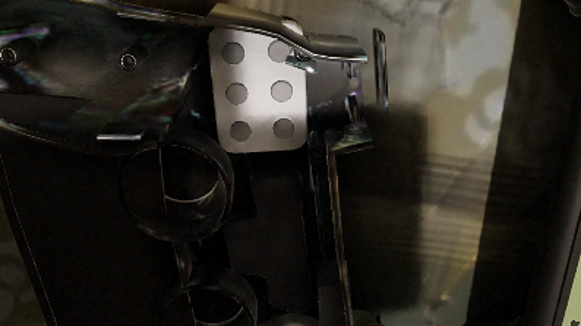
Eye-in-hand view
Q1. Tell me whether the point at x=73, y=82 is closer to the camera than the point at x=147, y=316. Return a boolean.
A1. True

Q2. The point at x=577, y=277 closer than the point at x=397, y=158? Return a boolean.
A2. True

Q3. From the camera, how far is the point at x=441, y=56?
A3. 15.2 cm.

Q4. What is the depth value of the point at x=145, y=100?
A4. 14.3 cm.

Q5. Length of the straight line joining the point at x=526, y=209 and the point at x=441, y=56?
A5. 5.5 cm.

